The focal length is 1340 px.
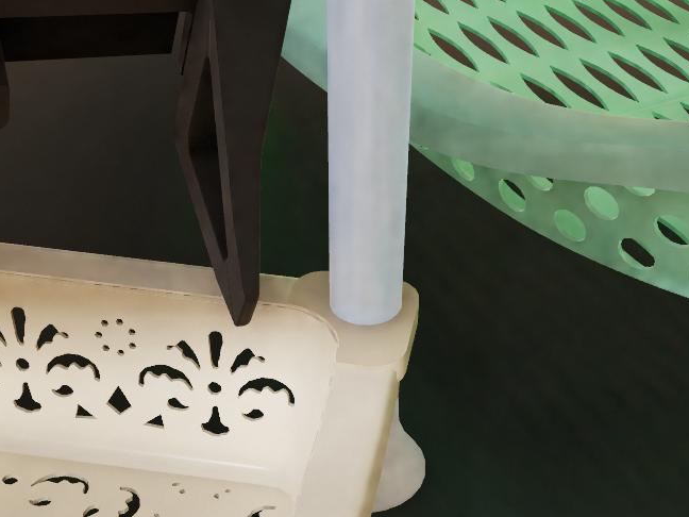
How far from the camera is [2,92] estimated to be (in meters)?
0.34

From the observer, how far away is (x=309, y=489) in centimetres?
28.1

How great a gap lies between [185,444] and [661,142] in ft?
0.47

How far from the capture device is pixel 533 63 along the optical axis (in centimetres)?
46.4

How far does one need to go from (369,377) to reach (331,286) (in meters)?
0.03

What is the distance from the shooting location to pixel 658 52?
47.0 centimetres

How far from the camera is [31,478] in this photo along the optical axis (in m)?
0.35

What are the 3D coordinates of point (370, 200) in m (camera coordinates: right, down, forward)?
(0.006, -0.013, 0.299)

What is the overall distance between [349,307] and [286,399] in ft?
0.12

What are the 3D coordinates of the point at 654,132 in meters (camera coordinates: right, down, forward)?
(0.070, -0.029, 0.300)

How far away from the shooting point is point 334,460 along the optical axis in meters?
0.29

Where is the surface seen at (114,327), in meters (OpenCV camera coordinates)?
(-0.057, 0.017, 0.338)

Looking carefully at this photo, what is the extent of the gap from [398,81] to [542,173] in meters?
0.05

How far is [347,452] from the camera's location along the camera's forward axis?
290 millimetres

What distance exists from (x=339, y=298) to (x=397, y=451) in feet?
0.17

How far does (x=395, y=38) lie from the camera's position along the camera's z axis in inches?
10.92

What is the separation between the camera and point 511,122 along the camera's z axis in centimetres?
32.5

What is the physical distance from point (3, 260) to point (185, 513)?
78 millimetres
